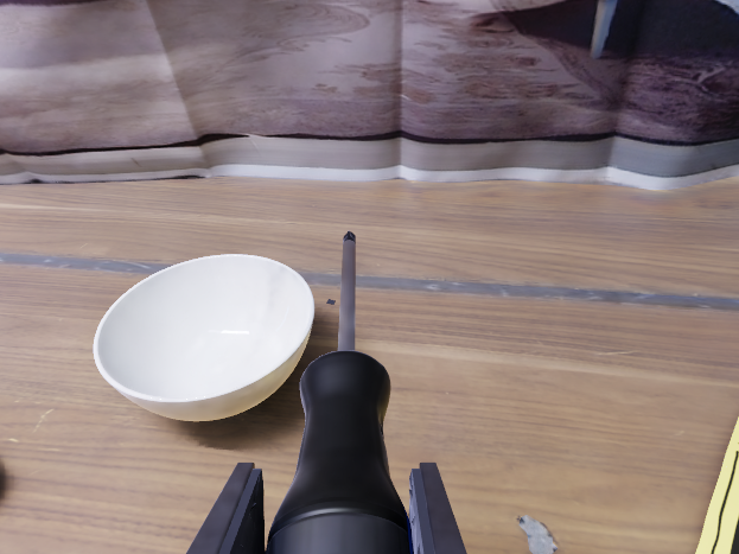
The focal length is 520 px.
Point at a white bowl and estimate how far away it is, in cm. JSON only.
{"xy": [157, 345], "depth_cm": 37.9}
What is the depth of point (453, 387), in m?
0.372
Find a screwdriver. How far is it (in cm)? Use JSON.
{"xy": [363, 522], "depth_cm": 10.7}
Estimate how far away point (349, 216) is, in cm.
56.8
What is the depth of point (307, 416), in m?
0.146
